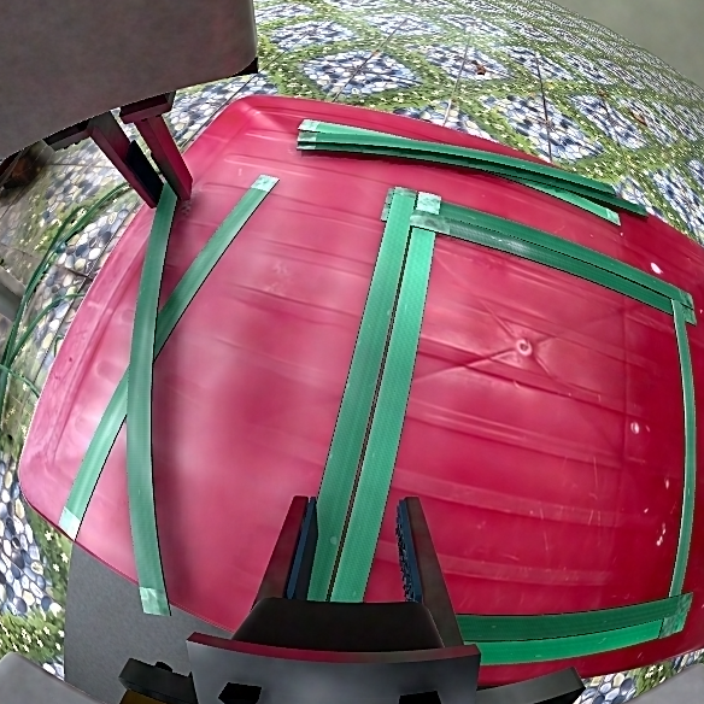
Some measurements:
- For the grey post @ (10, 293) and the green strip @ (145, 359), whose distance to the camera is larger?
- The grey post.
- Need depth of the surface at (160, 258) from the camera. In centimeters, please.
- Around 19.0 centimeters.
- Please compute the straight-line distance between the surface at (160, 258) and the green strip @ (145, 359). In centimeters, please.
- Around 6.5 centimeters.
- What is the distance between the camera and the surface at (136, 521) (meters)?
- Around 0.139 meters.
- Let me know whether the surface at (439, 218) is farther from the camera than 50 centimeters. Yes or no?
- No.
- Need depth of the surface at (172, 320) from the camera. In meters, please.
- Around 0.190 meters.
